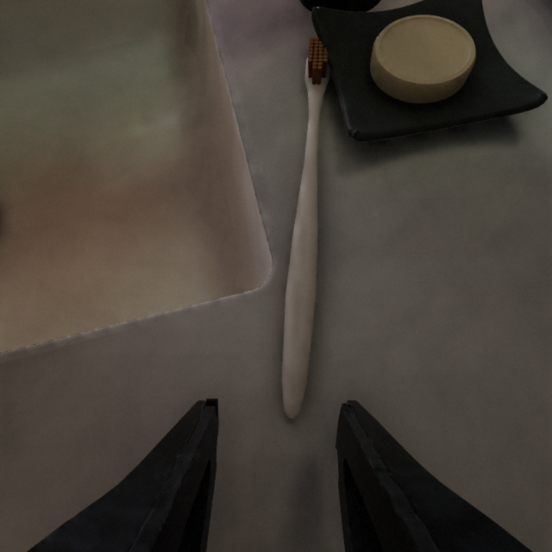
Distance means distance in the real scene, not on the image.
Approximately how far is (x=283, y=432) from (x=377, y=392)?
0.04 meters

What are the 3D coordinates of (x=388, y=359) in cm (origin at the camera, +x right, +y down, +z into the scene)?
(4.2, 3.1, 13.8)

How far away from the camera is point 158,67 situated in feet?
1.21

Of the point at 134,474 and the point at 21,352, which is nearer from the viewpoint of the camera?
the point at 134,474

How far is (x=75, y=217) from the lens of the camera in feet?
1.09

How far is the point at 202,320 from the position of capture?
0.490 feet

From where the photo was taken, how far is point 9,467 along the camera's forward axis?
5.31 inches

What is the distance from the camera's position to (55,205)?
1.114 feet

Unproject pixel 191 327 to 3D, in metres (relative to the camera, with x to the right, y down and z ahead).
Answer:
(-0.034, 0.021, 0.149)

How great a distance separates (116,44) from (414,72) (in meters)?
0.33

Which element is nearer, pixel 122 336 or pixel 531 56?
pixel 122 336

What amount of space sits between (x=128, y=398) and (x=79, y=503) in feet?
0.12

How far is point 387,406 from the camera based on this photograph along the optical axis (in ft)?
0.43

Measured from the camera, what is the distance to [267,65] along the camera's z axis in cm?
19.8

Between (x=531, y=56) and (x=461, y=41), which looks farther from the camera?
(x=531, y=56)

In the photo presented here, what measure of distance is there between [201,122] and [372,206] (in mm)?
228

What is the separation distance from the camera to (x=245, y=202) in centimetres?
24.2

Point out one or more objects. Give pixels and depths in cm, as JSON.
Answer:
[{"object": "round soap bar", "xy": [445, 56], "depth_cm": 16.2}, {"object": "white toothbrush", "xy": [302, 268], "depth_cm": 14.7}]
